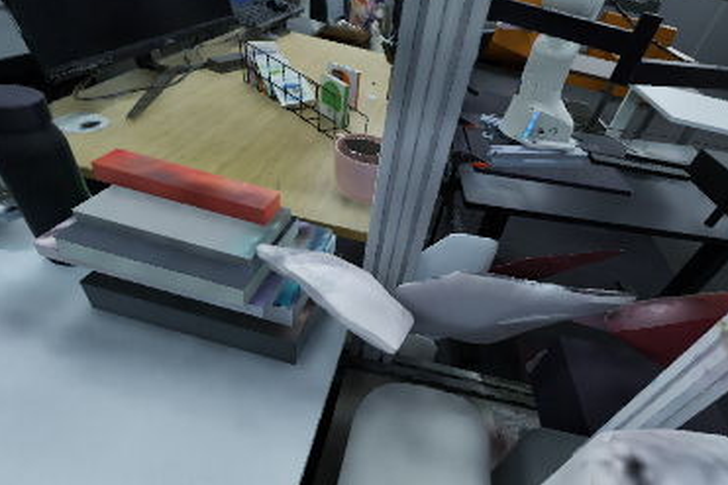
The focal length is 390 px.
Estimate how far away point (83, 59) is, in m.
0.761
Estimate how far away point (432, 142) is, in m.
0.463
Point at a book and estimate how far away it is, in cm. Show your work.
Position in the image: (167, 175)
Edge pixels: (94, 160), (278, 210)
Size in the image = sqrt((278 - 94)**2 + (210 - 160)**2) = 191 px
Physical size ~ 22.2 cm
Distance = focal length * physical size / size in the image = 390 * 22.2 / 191 = 45.3 cm
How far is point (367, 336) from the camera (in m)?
0.305
